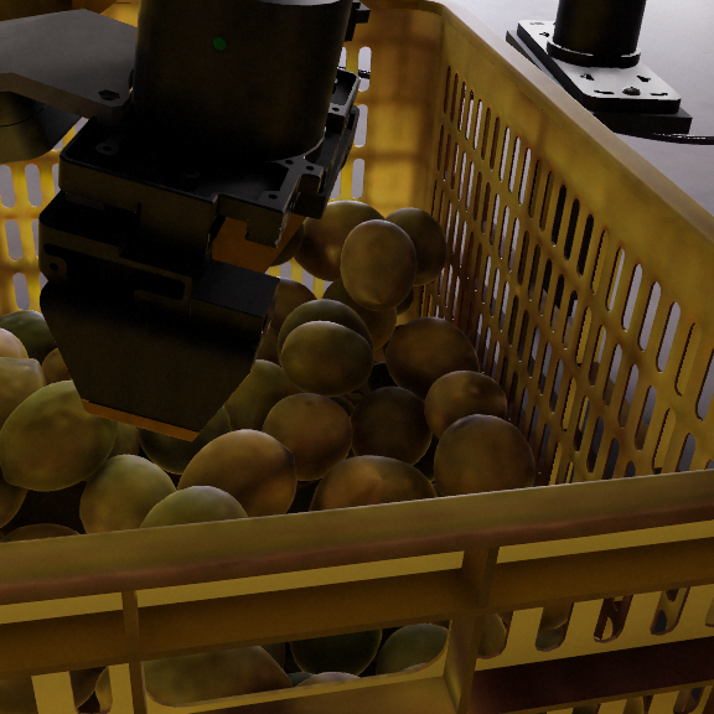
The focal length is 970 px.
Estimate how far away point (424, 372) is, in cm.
56.0
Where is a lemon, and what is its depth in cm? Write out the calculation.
Position in the image: (42, 441)
Opposite edges: (17, 407), (87, 477)
Size in pixels = √((87 - 17)² + (477 - 407)²) = 99 px
Physical size ≈ 4.7 cm
Depth = focal length · physical size / size in pixels = 970 · 4.7 / 99 = 46.1 cm
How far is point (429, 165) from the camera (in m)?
0.66
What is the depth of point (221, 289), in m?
0.26
